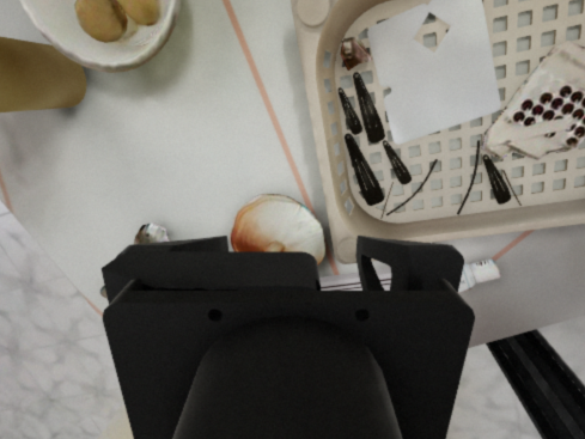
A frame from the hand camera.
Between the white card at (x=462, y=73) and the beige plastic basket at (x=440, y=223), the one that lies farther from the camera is the beige plastic basket.
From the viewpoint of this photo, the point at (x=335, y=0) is 175mm away.
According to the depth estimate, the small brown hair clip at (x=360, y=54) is 202mm from the camera.
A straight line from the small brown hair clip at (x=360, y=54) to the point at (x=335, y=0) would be 37mm long.
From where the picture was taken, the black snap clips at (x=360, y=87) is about 219mm away.
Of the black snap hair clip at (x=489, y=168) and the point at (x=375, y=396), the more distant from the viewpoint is the black snap hair clip at (x=489, y=168).
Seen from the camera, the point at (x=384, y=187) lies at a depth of 246mm.
